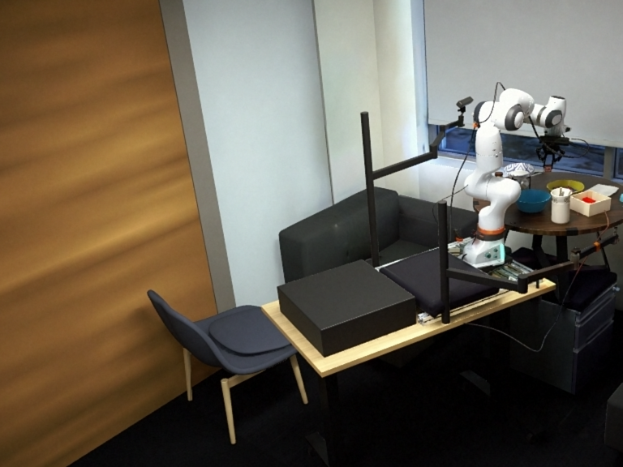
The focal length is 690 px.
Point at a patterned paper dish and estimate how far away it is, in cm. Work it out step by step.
Location: (517, 168)
Edges: (503, 171), (534, 171)
Size in pixels = 534 - 503 = 31 px
Physical size ≈ 14.9 cm
Depth = focal length · physical size / size in pixels = 690 · 14.9 / 31 = 331.6 cm
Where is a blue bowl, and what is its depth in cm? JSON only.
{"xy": [539, 201], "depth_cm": 341.1}
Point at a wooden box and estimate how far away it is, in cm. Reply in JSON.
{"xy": [590, 208], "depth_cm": 321.5}
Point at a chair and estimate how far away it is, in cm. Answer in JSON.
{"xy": [223, 343], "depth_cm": 373.3}
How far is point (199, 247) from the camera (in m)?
3.94
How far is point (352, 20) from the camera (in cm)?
446.7
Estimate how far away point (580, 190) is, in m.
3.35
